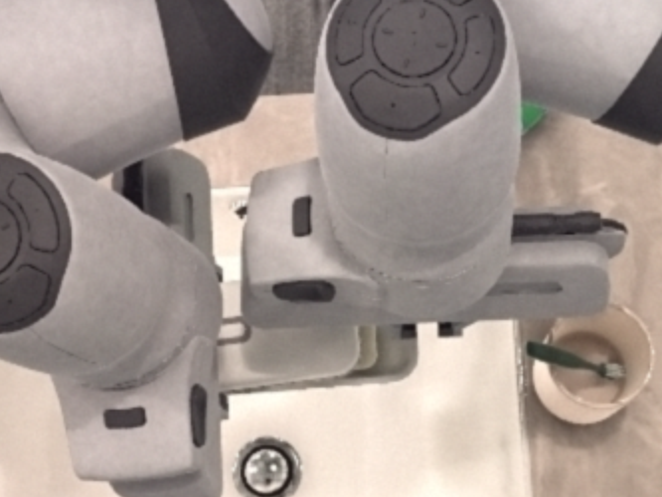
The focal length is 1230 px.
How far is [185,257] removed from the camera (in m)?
0.60

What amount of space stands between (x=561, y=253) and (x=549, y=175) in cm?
38.4

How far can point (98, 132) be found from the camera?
1.795 feet

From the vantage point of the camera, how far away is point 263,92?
1.87m

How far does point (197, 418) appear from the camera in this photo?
0.62m

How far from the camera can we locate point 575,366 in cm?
85.7

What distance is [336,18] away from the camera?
0.47m

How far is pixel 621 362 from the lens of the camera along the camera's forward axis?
0.94 meters

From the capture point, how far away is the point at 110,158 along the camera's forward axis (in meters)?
0.56

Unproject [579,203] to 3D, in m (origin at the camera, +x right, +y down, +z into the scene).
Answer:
(0.200, -0.036, 0.977)

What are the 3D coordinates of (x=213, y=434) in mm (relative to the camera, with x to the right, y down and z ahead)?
(-65, 104, 688)

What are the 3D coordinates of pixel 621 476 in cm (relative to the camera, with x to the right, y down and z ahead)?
(22.3, 17.5, 92.5)

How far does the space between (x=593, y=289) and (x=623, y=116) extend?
13.2 centimetres

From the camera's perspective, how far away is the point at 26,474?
3.353ft

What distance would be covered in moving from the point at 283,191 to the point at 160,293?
0.09 metres
